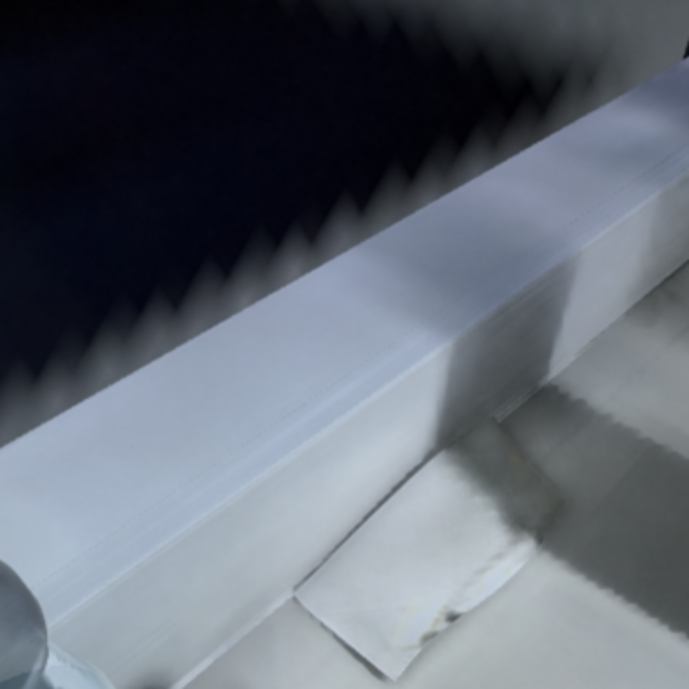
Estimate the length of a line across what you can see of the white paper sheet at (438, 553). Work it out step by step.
Physical span ≈ 7.4 cm
Edges: (388, 499), (482, 601)
Span in the image = sqrt((482 - 388)^2 + (601 - 499)^2) = 139 px
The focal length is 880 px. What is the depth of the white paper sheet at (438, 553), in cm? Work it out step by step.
Depth = focal length * physical span / span in the image = 880 * 7.4 / 139 = 46.8 cm
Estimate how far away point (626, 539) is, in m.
0.49
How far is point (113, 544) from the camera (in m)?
0.35
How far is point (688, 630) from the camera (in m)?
0.46
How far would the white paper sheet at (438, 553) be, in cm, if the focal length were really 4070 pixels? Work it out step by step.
Depth = focal length * physical span / span in the image = 4070 * 7.4 / 139 = 216.7 cm
